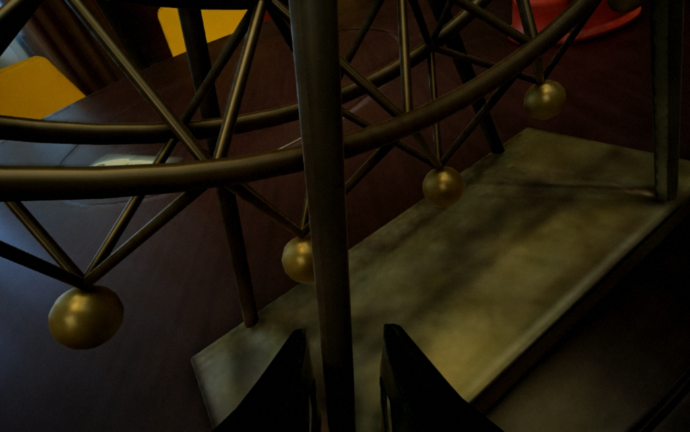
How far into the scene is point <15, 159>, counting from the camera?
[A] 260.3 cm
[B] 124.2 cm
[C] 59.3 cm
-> C
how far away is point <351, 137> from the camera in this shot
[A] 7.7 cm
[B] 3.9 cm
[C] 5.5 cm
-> A
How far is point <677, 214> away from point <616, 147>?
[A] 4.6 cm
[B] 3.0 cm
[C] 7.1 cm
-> A
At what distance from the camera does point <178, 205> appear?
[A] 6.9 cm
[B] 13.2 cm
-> A
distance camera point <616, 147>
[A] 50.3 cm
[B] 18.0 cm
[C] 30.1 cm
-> B
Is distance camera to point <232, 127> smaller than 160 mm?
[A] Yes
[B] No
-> A
